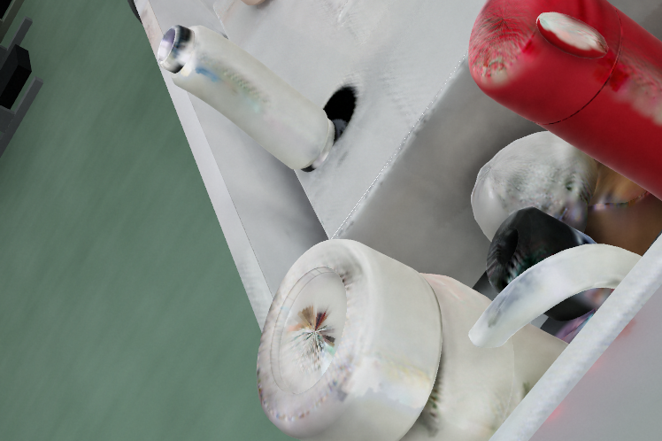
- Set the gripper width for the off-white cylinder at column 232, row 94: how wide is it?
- 3.9 centimeters
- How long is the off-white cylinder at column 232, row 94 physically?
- 11.8 centimeters
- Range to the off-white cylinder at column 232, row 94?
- 57.9 centimeters
